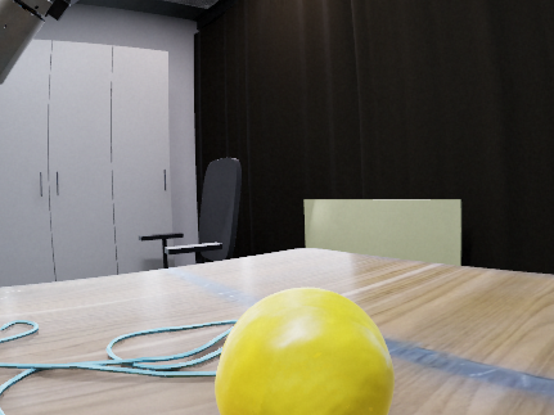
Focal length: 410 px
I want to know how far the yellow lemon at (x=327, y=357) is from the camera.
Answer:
Roughly 3.9 inches.
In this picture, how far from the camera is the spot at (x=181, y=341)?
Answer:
Roughly 9.3 inches.
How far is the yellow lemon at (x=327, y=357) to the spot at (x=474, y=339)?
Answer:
Roughly 6.0 inches.
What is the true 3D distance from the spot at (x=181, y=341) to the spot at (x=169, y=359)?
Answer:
Roughly 1.5 inches.
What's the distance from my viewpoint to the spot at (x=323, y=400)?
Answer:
Roughly 3.7 inches.
